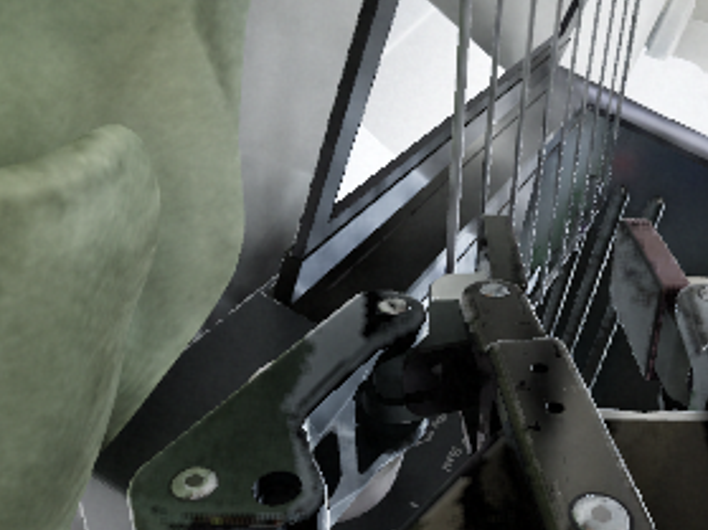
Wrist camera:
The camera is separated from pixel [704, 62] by 981 millimetres.
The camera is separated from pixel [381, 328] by 116 millimetres.
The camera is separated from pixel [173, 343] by 170 millimetres.
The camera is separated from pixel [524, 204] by 423 millimetres.
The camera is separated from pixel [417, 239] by 258 millimetres.
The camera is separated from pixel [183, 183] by 169 millimetres.
